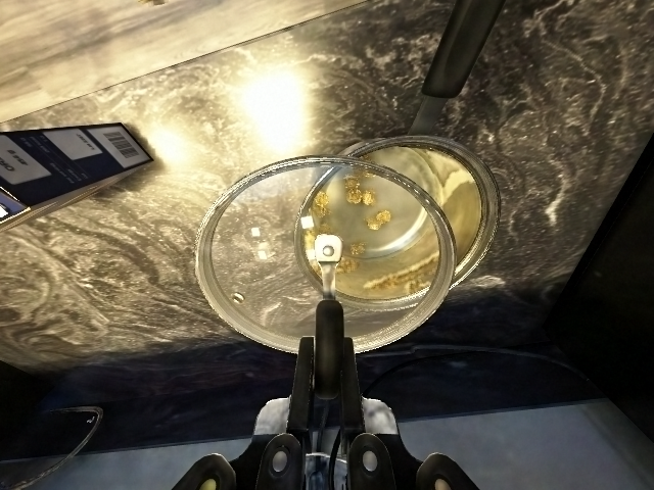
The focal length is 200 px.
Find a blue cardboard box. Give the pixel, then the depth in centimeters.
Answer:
(30, 169), 13.7 centimeters

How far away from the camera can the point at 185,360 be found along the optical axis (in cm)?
46.2

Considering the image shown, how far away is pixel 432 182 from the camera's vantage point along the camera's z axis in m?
0.238

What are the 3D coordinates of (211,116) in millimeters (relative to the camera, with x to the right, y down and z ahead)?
(-120, -133, 211)

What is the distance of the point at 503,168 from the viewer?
244 mm

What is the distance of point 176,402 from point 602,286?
88.8cm

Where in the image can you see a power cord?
(456,347)

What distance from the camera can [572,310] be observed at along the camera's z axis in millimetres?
341

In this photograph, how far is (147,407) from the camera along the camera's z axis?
0.530 m

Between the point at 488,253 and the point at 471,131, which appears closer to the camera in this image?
the point at 471,131

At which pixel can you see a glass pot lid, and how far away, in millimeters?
(374, 272), 112 millimeters

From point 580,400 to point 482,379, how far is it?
0.143m

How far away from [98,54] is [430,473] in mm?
1476

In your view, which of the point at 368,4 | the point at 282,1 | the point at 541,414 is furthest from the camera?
the point at 282,1

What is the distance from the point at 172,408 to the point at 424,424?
1.953ft

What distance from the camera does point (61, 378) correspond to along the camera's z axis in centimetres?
49.5

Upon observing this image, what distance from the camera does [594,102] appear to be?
0.688 ft

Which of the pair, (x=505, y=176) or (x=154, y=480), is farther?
(x=154, y=480)

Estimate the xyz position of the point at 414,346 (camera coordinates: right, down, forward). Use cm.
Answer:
(18.0, 21.0, 42.0)

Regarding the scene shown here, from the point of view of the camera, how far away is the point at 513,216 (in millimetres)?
279
